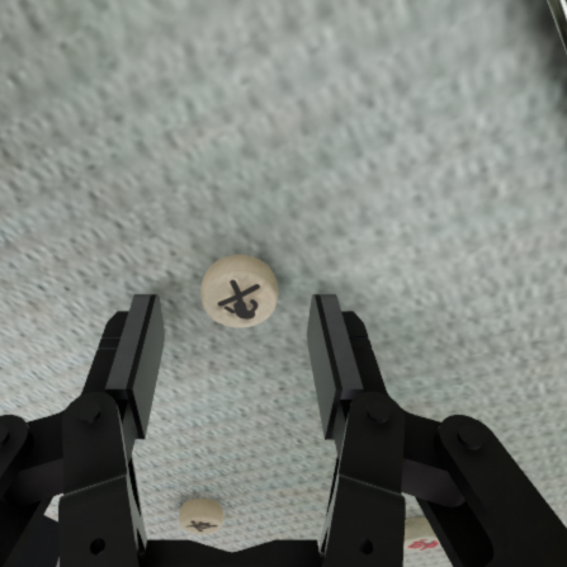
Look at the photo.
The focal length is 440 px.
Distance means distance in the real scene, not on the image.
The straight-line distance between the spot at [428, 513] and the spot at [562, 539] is 1.1 in.
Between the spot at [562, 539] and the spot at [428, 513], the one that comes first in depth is the spot at [562, 539].
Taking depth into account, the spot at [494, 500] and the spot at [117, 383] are 3.3 in apart.
